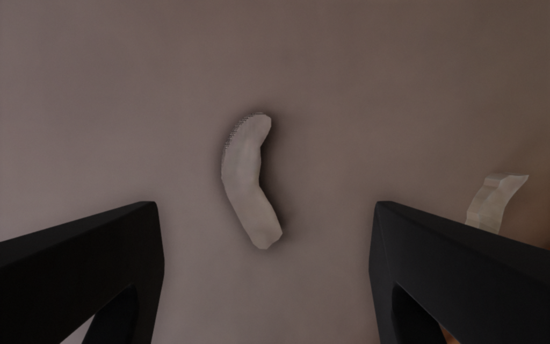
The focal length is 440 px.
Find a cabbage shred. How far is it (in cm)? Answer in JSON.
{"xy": [234, 156], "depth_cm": 9.3}
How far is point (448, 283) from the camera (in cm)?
4.4
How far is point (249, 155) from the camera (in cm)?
9.4
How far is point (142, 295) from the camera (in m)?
0.065
